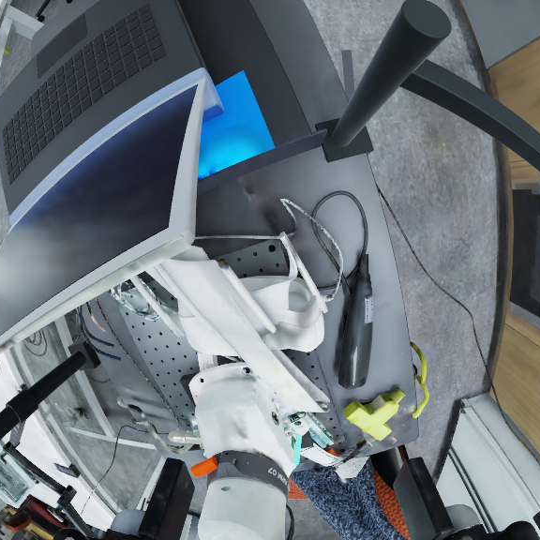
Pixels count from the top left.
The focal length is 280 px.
How far do the arm's fingertips sit from the yellow power outlet block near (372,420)? Reply in plain English.

The yellow power outlet block lies roughly 412 millimetres from the fingertips.

What's the move from fingertips to the white tag near (352,468), per gripper axis? Reply in plain English.

The fingertips will meet the white tag near (352,468) after a gripper-frame move of 114 millimetres to the right, 351 millimetres down and 234 millimetres forward.

Question for the scene: gripper goes 330 millimetres ahead in its facing direction — is the laptop near (141,91) still beyond it?

no

Pixel (337,353) and pixel (273,377), which one is more close to the robot fingers? Reply in plain English.

Given pixel (337,353) and pixel (273,377), the closer one to the gripper is pixel (273,377).

left/right distance from the fingertips to the laptop near (141,91)
Reply in plain English.

Laterally, the laptop near (141,91) lies away from the gripper tips by 174 millimetres to the left.

To get the tool pointing straight at pixel (300,91), which way do I go and by how much? Reply in plain English.

Lining up the fingers on pixel (300,91) means moving them 15 millimetres to the right and 270 millimetres up.

how far forward along the approach axis is pixel (300,91) relative to the finger tips
Reply in plain English.

Ignoring sideways offset, pixel (300,91) is ahead of the fingertips along the tool axis by 331 millimetres.

